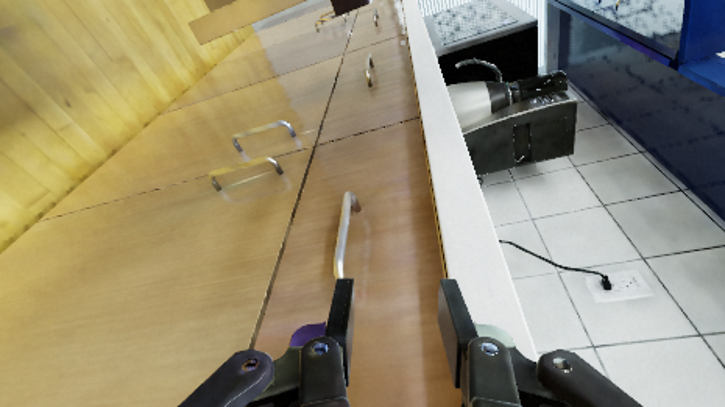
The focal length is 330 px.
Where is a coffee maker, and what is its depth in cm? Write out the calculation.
Pixel: (552, 109)
Opposite edges: (511, 82), (531, 163)
Apparent size = sqrt((531 - 511)^2 + (163 - 82)^2) = 83 px
True size: about 25.2 cm
Depth = focal length * true size / apparent size = 330 * 25.2 / 83 = 100.2 cm
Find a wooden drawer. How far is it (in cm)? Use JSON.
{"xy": [378, 70], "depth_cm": 65.1}
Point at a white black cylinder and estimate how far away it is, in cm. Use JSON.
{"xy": [491, 94], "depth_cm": 95.8}
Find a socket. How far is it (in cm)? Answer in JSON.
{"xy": [624, 292], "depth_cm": 77.5}
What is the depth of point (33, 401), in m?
0.290
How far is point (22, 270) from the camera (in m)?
0.483
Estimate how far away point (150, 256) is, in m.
0.405
